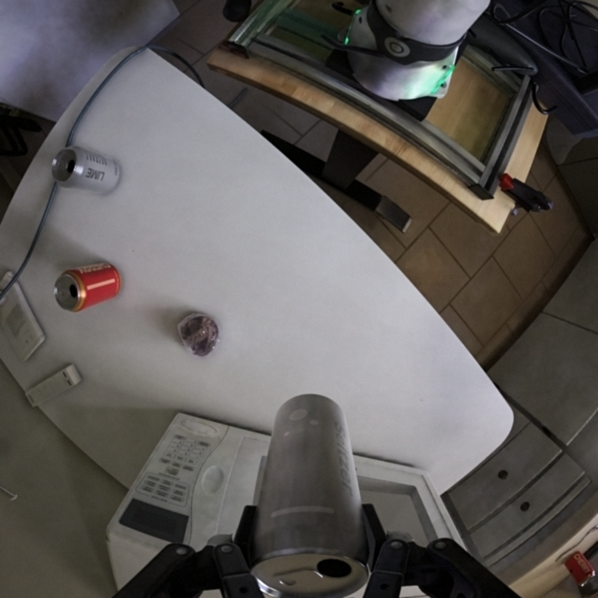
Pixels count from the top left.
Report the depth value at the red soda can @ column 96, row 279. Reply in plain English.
Approximately 407 mm.
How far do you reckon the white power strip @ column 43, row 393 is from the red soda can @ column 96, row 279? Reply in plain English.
It comes to 371 mm.
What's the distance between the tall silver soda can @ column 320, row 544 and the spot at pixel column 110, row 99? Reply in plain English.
Around 675 mm.
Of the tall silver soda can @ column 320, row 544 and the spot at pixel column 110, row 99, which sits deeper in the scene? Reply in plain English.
Probably the spot at pixel column 110, row 99.
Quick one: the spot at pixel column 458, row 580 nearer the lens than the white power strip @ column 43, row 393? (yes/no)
yes
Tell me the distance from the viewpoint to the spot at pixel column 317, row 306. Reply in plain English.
The depth is 496 mm.
